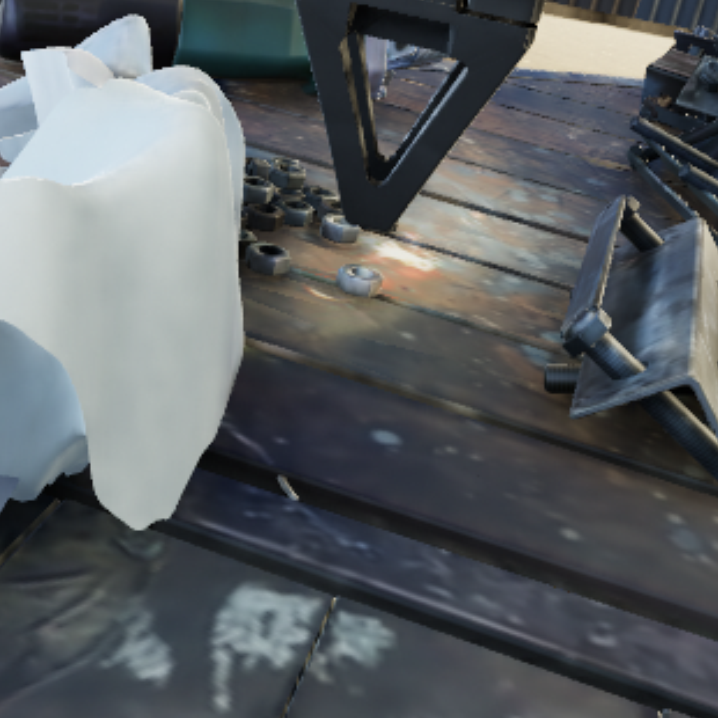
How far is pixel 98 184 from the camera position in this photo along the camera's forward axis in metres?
0.250

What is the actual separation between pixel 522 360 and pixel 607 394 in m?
0.062

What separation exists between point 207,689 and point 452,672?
0.161ft

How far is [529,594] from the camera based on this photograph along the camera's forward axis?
0.286 m

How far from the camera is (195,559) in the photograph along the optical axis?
0.885 feet

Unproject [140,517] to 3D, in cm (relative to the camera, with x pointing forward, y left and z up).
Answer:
(24.5, 4.1, -2.9)

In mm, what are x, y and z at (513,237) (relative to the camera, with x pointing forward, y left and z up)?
(504, -60, 47)

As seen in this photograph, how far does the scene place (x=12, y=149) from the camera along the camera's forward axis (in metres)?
0.378

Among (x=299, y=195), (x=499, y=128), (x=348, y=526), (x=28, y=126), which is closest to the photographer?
(x=348, y=526)

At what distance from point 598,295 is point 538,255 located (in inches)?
5.55

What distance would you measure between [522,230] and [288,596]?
0.916ft

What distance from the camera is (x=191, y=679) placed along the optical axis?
0.779ft

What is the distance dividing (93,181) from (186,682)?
0.095m

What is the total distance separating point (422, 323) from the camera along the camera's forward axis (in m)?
0.408

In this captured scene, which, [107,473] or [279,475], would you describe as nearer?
[107,473]

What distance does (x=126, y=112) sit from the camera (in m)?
0.288

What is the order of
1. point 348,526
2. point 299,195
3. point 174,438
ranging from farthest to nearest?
point 299,195 → point 348,526 → point 174,438

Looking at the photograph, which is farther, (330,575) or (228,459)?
(228,459)

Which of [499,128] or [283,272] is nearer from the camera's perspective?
[283,272]

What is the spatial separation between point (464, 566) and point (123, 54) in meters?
0.191

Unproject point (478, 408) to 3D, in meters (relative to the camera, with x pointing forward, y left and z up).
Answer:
(0.362, -0.033, -0.013)

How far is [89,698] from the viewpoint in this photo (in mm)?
227

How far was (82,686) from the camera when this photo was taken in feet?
0.753
